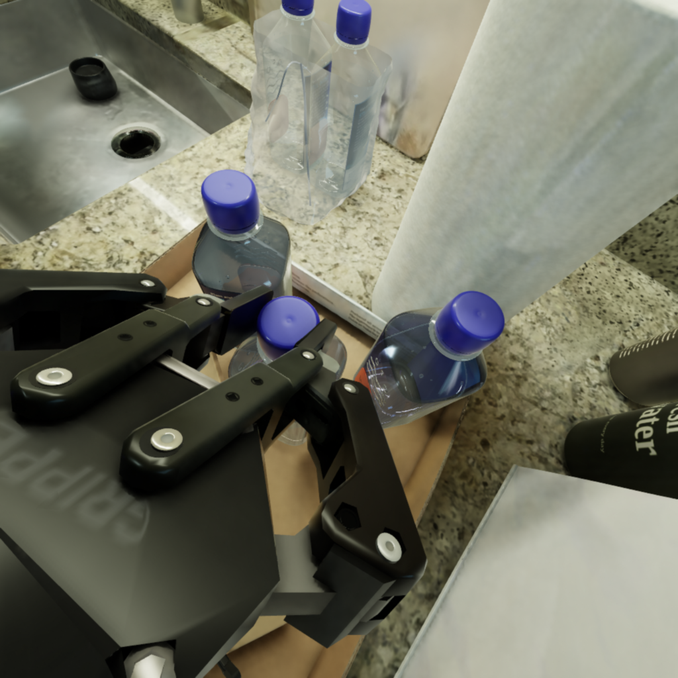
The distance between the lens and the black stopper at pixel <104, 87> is 0.63m.
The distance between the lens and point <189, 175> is 0.41m.
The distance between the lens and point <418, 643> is 0.21m.
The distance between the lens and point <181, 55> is 0.54m.
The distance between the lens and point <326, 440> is 0.11m.
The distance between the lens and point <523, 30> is 0.12m.
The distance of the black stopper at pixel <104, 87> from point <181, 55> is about 0.22m.
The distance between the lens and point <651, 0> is 0.10m.
